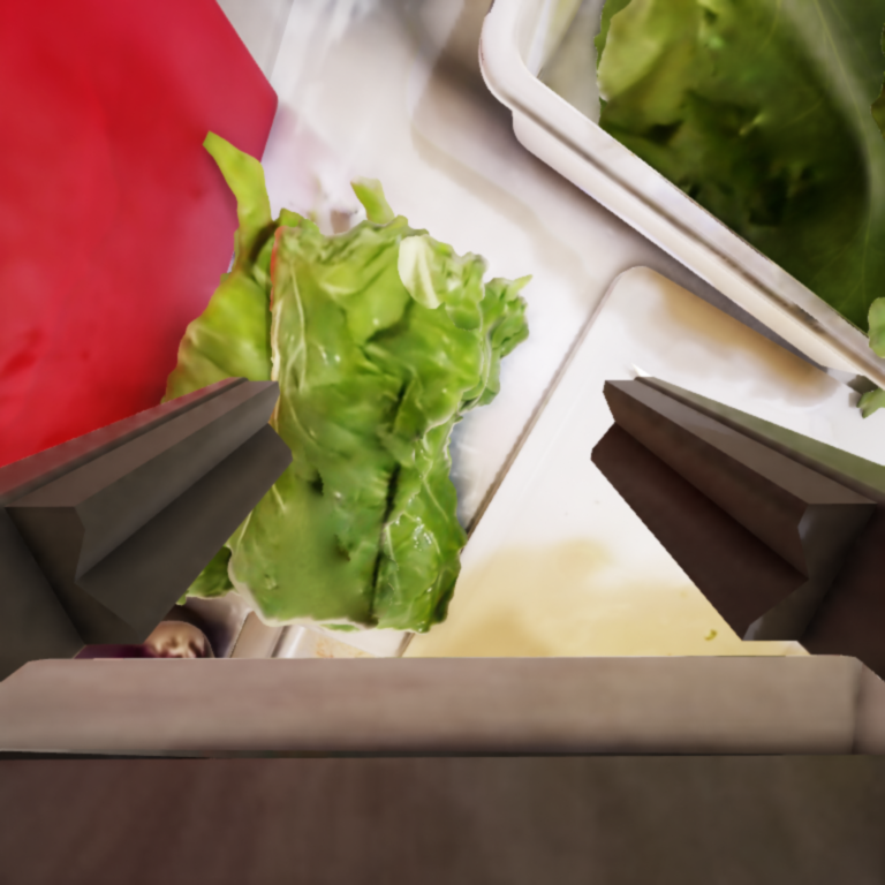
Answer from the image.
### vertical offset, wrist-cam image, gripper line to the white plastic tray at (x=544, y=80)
Nudge it 13.6 cm up.

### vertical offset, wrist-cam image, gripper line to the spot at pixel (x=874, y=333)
Nudge it 1.4 cm up.

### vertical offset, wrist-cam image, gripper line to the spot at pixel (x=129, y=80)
Nudge it 10.1 cm up.

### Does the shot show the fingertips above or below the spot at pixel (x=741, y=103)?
The fingertips appear below the spot at pixel (x=741, y=103) in the shot.

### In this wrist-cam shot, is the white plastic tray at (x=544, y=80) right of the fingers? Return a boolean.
True

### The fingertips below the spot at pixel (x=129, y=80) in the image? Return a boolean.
True.

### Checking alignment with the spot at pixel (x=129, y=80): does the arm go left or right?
Going by the photo, left.

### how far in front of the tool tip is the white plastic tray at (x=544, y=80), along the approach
About 16.8 cm, forward only.

